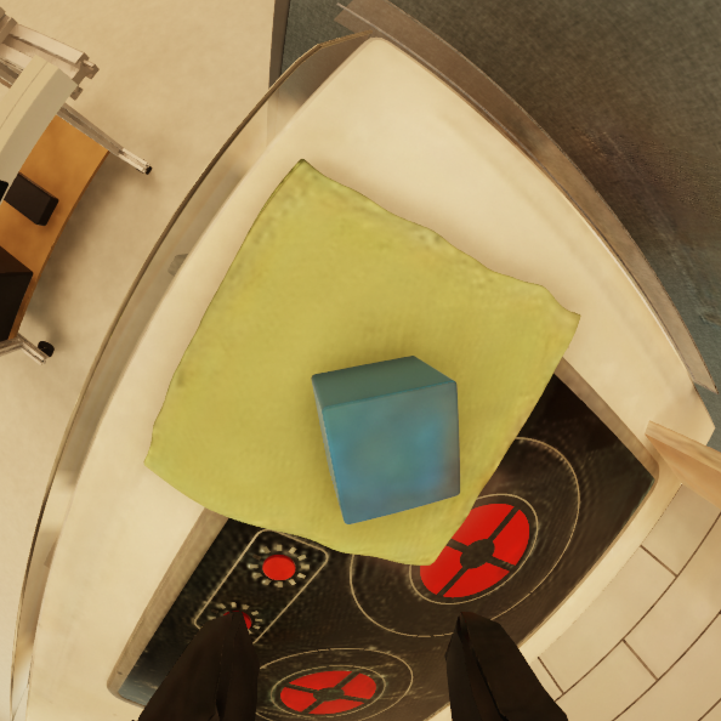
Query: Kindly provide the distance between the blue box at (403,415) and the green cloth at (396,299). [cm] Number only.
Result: 3.6
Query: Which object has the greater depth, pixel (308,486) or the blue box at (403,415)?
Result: pixel (308,486)
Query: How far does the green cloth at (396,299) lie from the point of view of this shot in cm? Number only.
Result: 10.6
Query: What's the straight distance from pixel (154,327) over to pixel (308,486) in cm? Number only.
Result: 6.7
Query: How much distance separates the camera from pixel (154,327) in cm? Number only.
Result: 10.8
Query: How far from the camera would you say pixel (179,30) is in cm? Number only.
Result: 58.9
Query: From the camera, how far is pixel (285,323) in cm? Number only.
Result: 10.3
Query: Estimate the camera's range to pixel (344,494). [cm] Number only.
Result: 8.5
